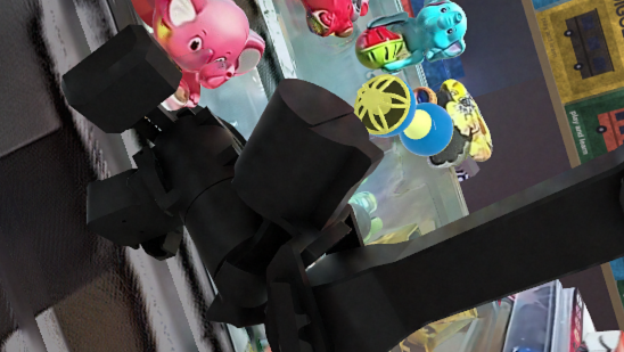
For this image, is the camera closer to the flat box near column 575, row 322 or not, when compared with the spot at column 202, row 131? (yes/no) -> No.
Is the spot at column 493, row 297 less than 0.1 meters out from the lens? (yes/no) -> No.
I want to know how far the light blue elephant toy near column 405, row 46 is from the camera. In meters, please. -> Around 0.582 meters.
